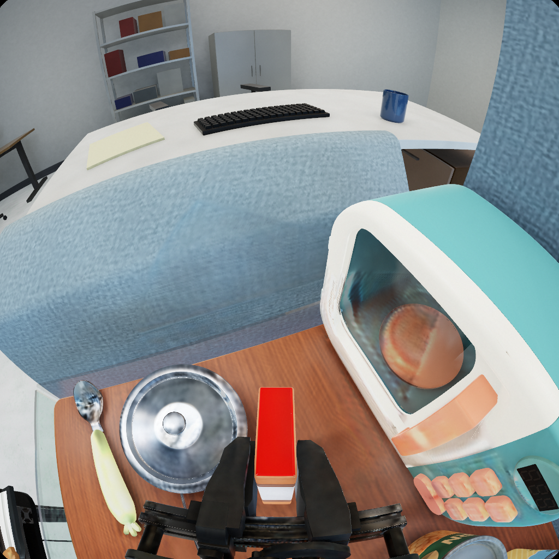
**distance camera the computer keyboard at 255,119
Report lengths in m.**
0.593 m

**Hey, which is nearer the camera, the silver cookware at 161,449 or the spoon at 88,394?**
the silver cookware

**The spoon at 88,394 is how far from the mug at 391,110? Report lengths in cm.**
91.6 cm

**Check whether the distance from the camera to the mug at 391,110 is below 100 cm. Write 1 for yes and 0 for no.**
1

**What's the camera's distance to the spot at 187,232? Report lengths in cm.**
24.4 cm

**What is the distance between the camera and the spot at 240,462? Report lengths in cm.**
9.0 cm

